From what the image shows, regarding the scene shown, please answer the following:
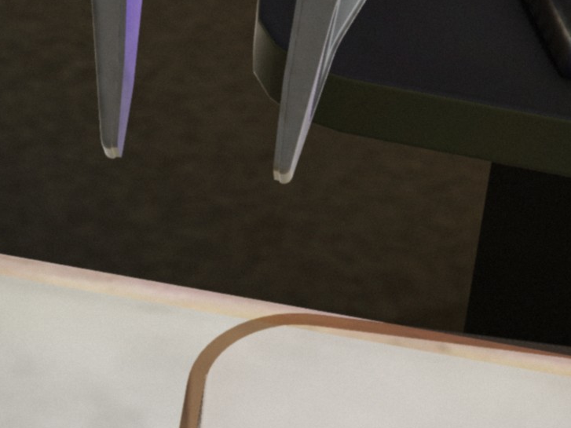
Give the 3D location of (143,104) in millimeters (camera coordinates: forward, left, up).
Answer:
(2119, 93, 72)

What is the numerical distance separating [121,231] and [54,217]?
0.04 meters

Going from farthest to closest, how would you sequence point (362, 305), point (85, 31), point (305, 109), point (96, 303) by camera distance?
1. point (85, 31)
2. point (362, 305)
3. point (96, 303)
4. point (305, 109)

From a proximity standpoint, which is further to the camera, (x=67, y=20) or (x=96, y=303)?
(x=67, y=20)

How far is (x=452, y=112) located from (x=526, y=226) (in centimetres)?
48.1

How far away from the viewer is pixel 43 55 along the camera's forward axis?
2.15 meters

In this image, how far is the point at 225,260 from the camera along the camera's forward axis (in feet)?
6.61

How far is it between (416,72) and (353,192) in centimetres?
104.1

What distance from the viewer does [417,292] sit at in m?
2.01

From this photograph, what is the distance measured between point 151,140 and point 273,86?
104.9 centimetres

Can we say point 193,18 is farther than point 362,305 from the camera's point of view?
Yes

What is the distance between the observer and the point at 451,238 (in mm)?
2047

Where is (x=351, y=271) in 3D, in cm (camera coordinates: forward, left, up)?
(201.7, -4.1, -3.6)

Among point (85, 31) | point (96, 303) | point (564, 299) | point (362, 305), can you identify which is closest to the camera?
point (96, 303)

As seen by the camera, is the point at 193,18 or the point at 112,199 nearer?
the point at 112,199

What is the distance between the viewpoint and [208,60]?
7.081ft

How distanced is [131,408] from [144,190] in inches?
47.13

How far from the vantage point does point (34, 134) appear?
82.21 inches

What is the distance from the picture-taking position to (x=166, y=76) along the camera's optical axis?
2.14 metres

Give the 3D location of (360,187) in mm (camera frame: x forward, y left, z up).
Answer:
(2076, -49, 17)

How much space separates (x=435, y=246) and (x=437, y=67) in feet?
3.31

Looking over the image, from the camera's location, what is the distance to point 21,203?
203.8cm

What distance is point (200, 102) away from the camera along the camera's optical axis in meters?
2.12
